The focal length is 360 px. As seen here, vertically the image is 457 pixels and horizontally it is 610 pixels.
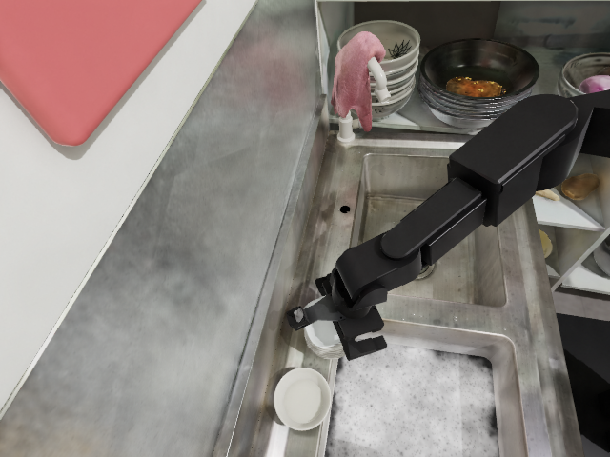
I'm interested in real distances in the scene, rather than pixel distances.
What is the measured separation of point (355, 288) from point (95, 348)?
0.30m

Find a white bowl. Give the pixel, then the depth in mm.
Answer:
(302, 395), 598 mm

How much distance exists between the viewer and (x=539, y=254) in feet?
2.33

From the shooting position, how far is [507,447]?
0.60 metres

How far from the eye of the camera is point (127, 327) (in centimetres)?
28.3

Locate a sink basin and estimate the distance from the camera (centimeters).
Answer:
(510,427), 59.6 centimeters

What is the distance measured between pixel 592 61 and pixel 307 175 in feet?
2.68

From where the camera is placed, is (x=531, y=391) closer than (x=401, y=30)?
Yes

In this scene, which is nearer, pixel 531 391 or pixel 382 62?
pixel 531 391

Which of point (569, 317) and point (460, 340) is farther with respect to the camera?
point (569, 317)

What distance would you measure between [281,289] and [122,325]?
39.2cm

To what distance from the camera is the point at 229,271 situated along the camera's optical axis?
0.47 meters

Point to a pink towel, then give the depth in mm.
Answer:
(347,84), 729 mm

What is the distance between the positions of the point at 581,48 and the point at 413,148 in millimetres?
656

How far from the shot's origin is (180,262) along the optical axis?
35.0 centimetres

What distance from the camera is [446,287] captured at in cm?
89.8

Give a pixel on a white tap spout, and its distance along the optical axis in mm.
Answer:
[382,88], 682 mm

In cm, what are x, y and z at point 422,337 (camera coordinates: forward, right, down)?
(70.5, 23.1, 21.5)

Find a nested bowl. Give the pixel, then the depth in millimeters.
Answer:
(506, 73), 929 millimeters

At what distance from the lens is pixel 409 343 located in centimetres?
74.1

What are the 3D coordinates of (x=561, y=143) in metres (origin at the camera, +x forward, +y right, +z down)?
(0.461, 0.330, -0.110)

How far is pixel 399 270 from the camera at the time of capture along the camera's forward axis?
466 mm
